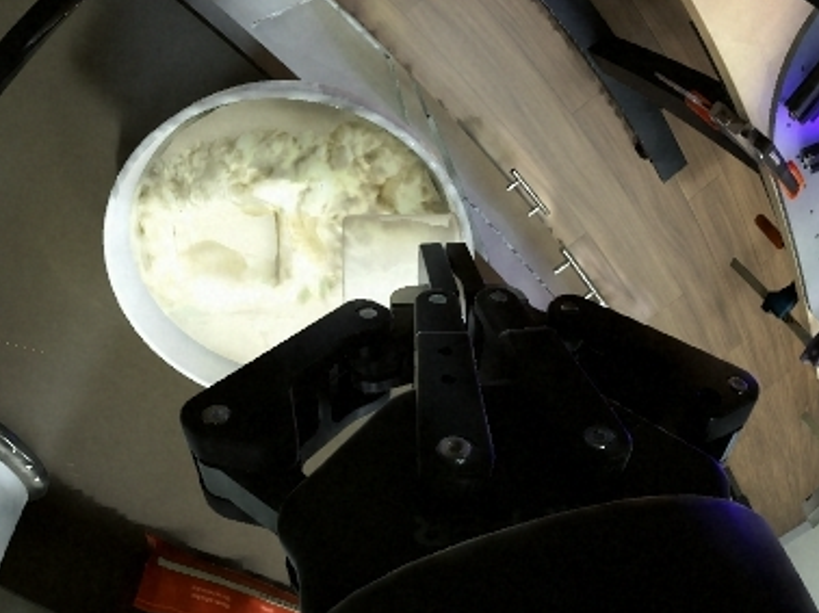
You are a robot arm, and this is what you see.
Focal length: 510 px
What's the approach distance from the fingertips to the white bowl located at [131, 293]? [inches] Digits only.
1.7
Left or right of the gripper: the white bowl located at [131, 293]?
left
